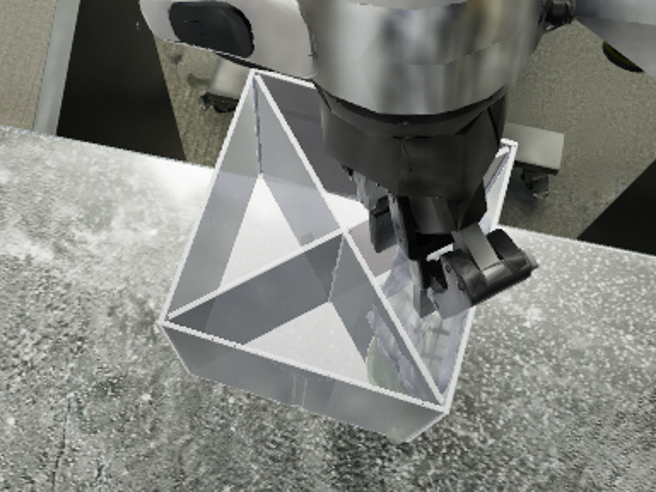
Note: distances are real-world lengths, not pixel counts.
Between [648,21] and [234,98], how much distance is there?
49.54 inches

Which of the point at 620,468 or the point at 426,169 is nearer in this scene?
the point at 426,169

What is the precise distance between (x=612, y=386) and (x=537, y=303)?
0.073 meters

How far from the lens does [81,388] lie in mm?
583

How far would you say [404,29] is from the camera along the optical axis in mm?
250

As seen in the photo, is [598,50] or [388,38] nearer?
[388,38]

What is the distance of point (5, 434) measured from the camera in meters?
0.572

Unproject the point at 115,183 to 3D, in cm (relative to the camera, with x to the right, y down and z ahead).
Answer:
(-15.0, -4.4, 62.8)

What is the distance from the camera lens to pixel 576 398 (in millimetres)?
596

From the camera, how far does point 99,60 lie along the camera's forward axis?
0.795m

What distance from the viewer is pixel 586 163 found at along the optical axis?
1597mm

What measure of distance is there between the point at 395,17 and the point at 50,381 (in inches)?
16.55

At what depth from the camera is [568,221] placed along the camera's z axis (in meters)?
1.562

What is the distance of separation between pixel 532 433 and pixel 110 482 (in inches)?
10.80

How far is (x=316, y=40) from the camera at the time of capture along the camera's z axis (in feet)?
0.885

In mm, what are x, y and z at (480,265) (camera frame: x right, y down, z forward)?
(59, 8, 347)

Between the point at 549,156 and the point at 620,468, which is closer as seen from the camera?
the point at 620,468

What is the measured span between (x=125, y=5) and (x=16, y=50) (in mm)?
831

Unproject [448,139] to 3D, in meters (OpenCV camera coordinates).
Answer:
(0.041, -0.037, 0.309)

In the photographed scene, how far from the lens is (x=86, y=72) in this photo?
29.61 inches

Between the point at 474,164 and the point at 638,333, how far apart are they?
33.6cm

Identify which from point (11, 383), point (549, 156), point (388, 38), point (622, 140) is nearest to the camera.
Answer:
point (388, 38)

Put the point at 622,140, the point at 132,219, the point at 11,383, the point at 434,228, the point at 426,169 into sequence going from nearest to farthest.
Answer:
the point at 426,169, the point at 434,228, the point at 11,383, the point at 132,219, the point at 622,140
